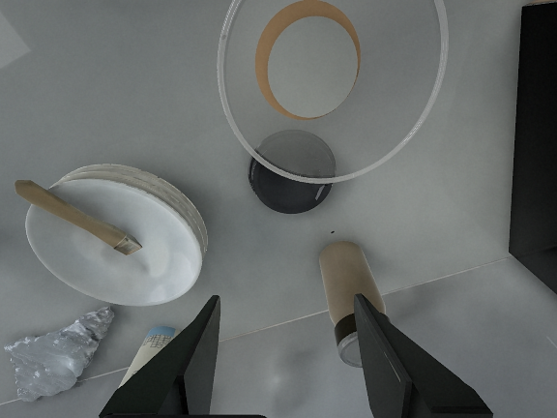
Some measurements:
* **the crumpled silvery bag at (54, 367) distance from viewpoint:** 44.6 centimetres
* **pixel (295, 350) z distance from camera:** 36.7 centimetres
* **lens-to-wooden brush at (48, 202) distance:** 21.7 centimetres
* **farthest of pixel (301, 27) and the brown container at (342, 283):** the brown container at (342, 283)
